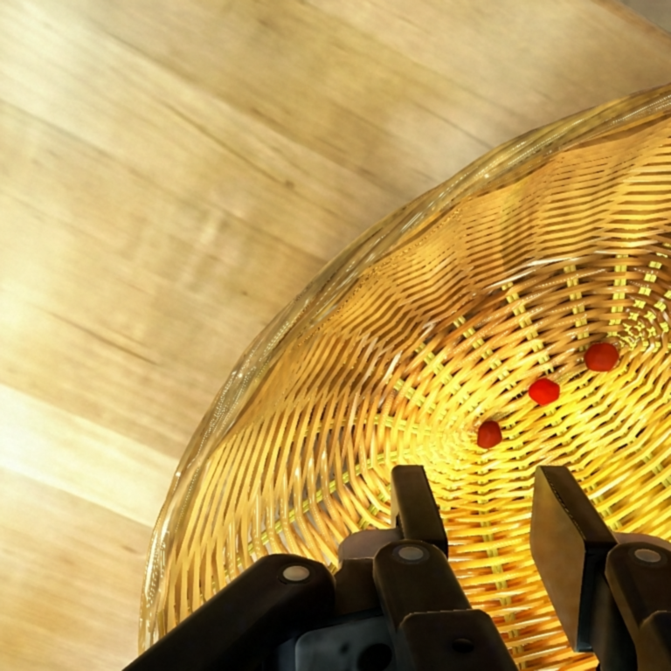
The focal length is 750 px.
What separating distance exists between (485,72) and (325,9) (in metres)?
0.047

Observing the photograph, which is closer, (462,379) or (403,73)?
(403,73)

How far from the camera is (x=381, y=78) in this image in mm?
207

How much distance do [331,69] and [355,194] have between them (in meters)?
0.035

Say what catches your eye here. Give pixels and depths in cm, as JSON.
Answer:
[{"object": "small red bead", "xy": [490, 437], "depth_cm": 23.0}]

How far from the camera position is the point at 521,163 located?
0.152m

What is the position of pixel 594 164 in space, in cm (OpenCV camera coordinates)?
(5.8, -3.8, 16.8)

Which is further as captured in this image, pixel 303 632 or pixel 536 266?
pixel 536 266

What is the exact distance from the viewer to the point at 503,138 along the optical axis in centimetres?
21.5

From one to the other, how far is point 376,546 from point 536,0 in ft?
0.504

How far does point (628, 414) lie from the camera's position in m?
0.243

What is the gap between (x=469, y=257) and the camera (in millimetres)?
204

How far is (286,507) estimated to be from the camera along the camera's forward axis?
0.215 metres

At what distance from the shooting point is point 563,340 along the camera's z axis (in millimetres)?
230

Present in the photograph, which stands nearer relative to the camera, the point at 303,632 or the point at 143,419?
the point at 303,632

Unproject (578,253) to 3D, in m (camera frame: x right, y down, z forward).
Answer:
(0.071, -0.024, 0.220)

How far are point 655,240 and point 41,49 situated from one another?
179 mm

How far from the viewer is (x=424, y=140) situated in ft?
0.700
